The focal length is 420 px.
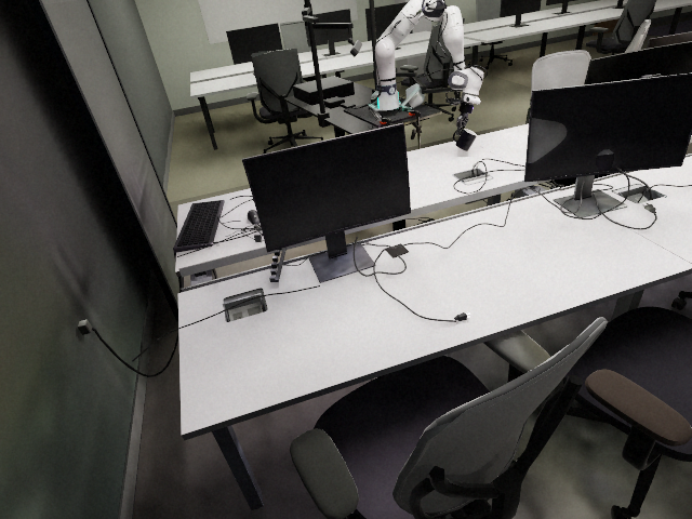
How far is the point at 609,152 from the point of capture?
1.661 meters

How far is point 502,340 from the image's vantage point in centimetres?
131.0

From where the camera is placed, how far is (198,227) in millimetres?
2036

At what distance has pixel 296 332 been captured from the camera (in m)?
1.396

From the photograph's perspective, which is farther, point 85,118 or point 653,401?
point 85,118

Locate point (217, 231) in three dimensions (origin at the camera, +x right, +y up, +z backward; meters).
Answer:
(-0.611, 0.131, -2.020)

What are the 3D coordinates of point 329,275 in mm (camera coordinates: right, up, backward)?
(-64, -60, -1622)

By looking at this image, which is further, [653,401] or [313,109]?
[313,109]

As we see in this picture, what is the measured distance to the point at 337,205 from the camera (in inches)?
60.43

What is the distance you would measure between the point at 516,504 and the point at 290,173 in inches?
45.16

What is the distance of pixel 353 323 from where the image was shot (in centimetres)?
140.1

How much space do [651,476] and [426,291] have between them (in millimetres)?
1009

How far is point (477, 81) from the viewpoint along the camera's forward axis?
225.6cm

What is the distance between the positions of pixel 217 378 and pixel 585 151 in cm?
158.5

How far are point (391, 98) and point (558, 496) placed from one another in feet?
7.056

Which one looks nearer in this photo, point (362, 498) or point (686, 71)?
point (362, 498)

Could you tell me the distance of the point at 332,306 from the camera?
1.483m
